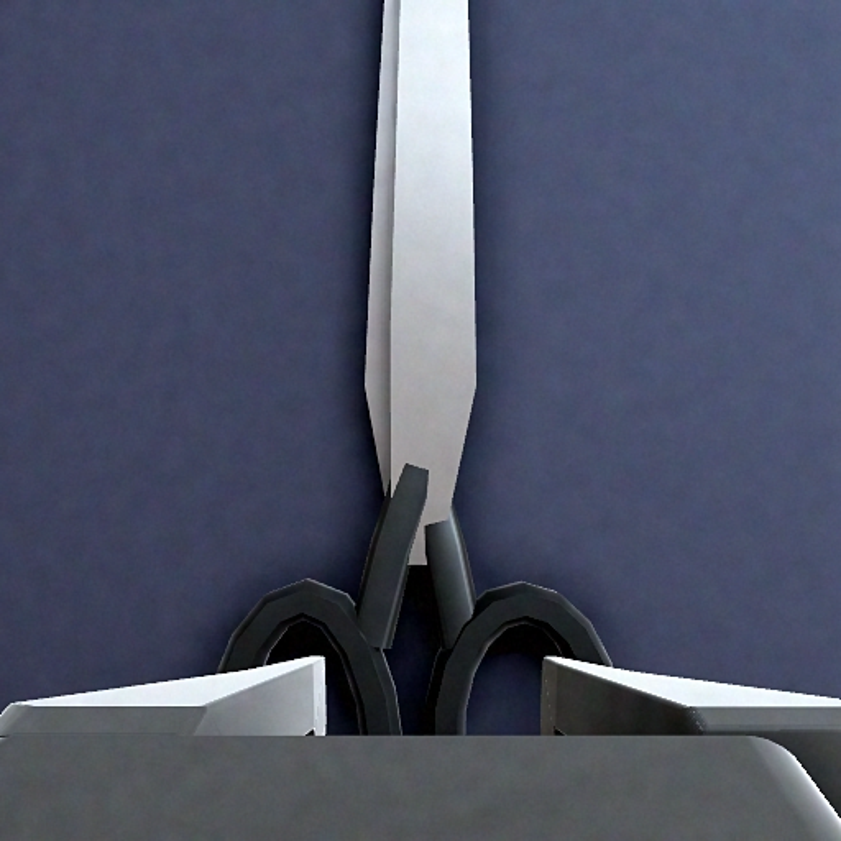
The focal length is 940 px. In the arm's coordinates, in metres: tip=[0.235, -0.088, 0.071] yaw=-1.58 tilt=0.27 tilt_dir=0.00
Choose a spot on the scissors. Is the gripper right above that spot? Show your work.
Scissors: pixel (436, 284)
Going straight down, the gripper lands at: (431, 663)
Offset right in the picture ≈ 0.001 m
Offset up in the picture ≈ 0.075 m
Picture right, in the arm's axes = (cos(yaw), sin(yaw)) = (cos(-1.58), sin(-1.58)) = (-0.009, -1.000)
Picture up, in the arm's axes = (-sin(yaw), cos(yaw)) = (1.000, -0.009)
Move = offset right × picture right + offset up × picture up = 0.001 × (-0.009, -1.000) + 0.075 × (1.000, -0.009) = (0.075, -0.002) m
Goal = tip + move = (0.235, -0.088) + (0.075, -0.002) = (0.310, -0.090) m
Distance to move = √(0.075² + (-0.002)²) = 0.075 m
Lined up (within 0.02 m)? 0.075 ≥ 0.02, so no
